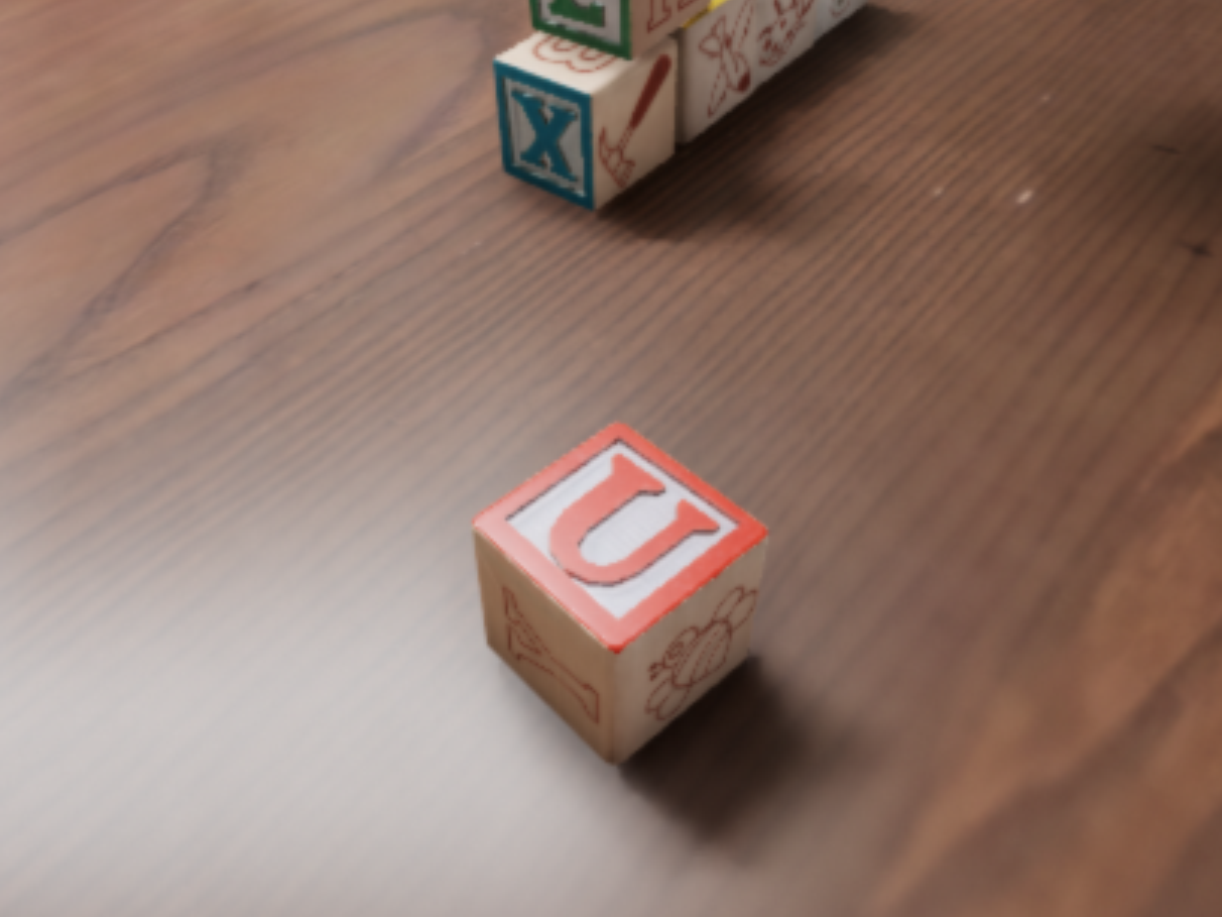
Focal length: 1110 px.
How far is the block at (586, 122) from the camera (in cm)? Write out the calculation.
True span ≈ 4.1 cm
Edge pixels: (499, 120), (674, 125)
Span in the image = √((674 − 499)² + (125 − 120)²) = 175 px
Distance = focal length × true span / span in the image = 1110 × 4.1 / 175 = 26.0 cm
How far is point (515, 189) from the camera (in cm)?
26.4
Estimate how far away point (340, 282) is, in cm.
24.5
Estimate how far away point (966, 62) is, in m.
0.284
